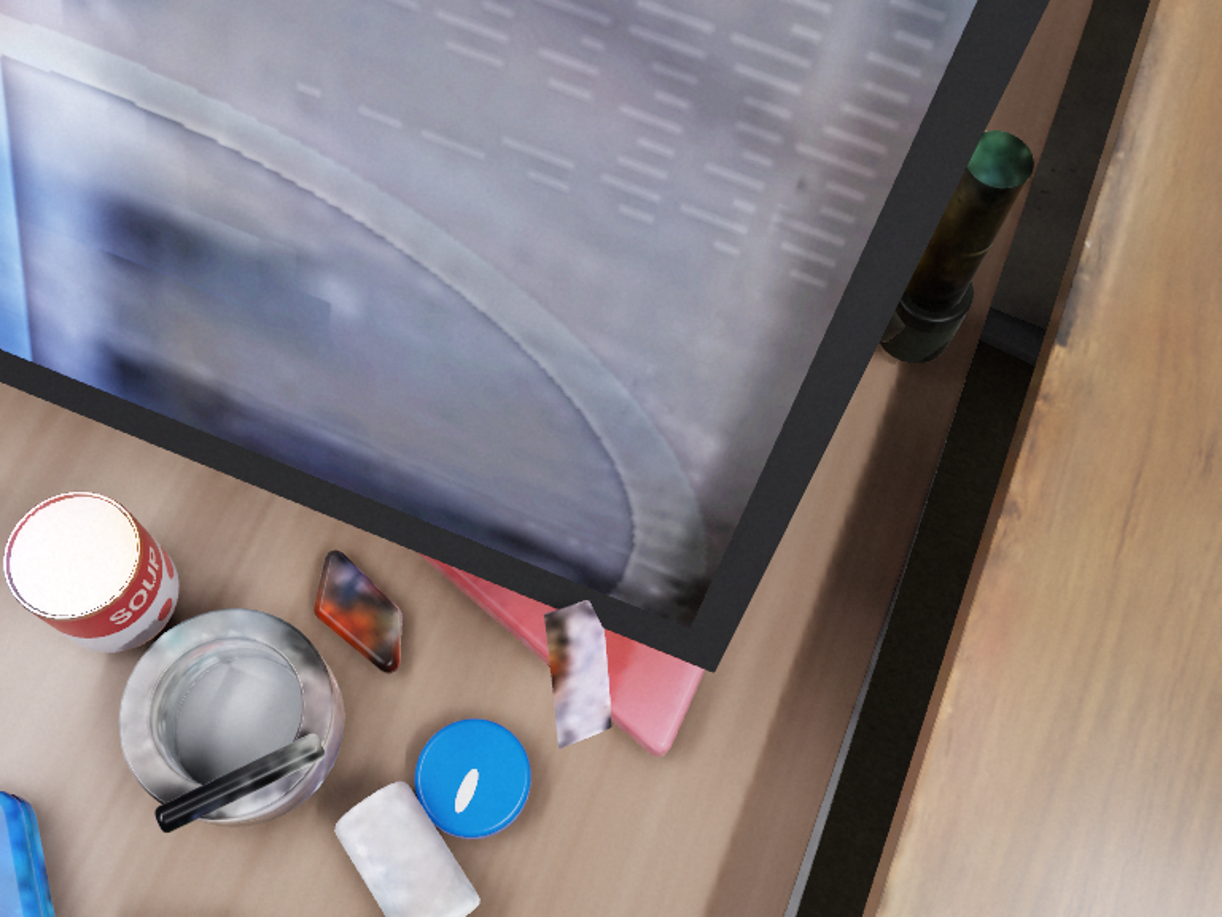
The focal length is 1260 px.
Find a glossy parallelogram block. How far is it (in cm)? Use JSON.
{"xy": [347, 618], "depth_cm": 70.4}
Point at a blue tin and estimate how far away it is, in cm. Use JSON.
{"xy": [465, 774], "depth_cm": 67.3}
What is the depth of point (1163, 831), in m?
0.590
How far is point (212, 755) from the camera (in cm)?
68.5
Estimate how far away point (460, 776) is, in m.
0.672
